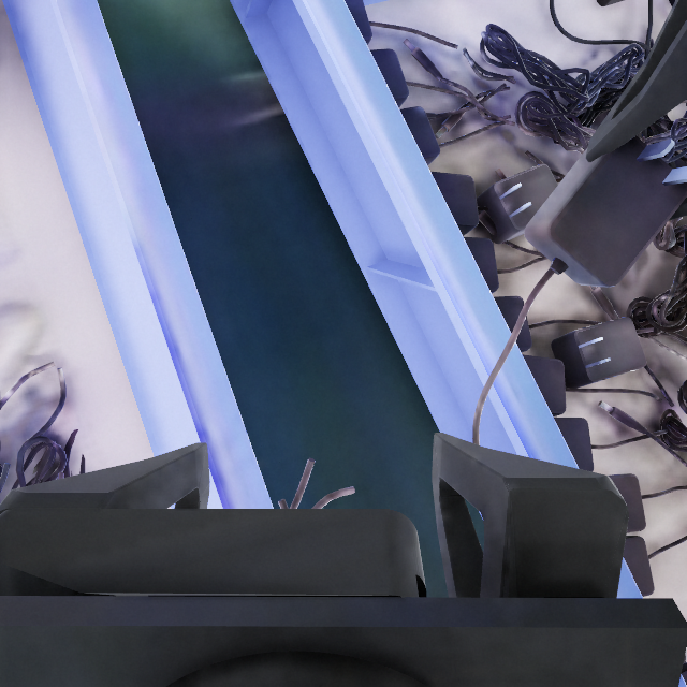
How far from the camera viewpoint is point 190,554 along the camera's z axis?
12.0 centimetres

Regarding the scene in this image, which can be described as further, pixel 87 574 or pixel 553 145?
pixel 553 145

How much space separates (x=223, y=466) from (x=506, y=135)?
0.319 m

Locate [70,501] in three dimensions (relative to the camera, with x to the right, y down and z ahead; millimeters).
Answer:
(-45, 26, 129)

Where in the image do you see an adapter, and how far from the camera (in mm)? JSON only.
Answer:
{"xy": [628, 181], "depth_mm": 269}

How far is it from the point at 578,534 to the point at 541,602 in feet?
0.092

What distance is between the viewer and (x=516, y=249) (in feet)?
1.643

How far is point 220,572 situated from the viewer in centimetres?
11.6

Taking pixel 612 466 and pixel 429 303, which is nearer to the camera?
pixel 429 303

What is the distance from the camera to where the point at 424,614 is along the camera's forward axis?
103 mm

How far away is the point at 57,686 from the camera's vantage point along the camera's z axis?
105mm

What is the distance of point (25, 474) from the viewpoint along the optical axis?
368 mm

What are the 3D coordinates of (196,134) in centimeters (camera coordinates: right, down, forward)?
(-8.4, -12.0, 44.7)

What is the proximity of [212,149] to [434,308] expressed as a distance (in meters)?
0.157

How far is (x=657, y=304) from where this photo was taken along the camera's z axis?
1.612ft

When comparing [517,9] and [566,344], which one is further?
[517,9]

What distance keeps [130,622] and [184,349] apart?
0.749ft

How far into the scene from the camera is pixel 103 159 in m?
0.334
